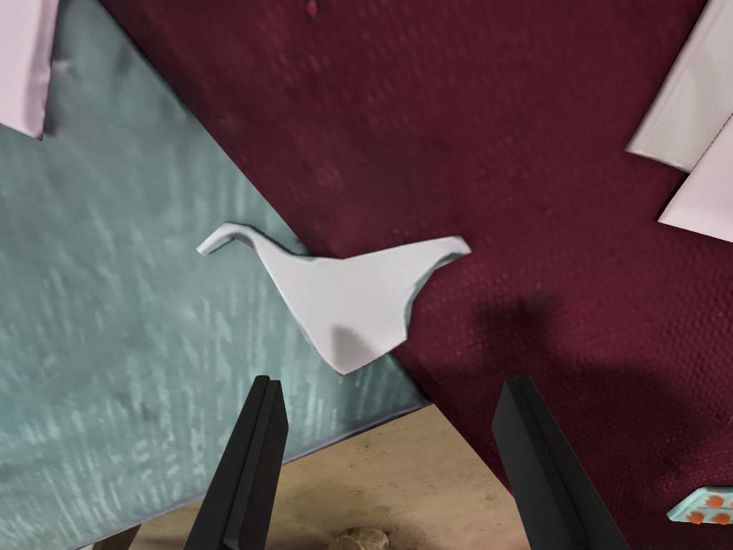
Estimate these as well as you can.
Which has the lower depth value, the white curved fabric scrap at (317, 289) or the blister pack at (714, 500)? Answer in JSON.
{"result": "white curved fabric scrap"}
Does the gap between the lens and the surface at (28, 90) exceed 5 cm? Answer in JSON.
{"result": true}
need distance the white curved fabric scrap at (317, 289) to the blister pack at (714, 500)
(Unit: cm) Answer in JSON.
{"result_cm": 27.4}
What depth would a depth sensor at the camera report for the surface at (683, 242)? (Unit: cm) Answer in JSON.
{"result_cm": 13.5}
Which has the lower depth value, the surface at (704, 151) or the surface at (512, 356)? Answer in JSON.
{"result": "surface at (704, 151)"}
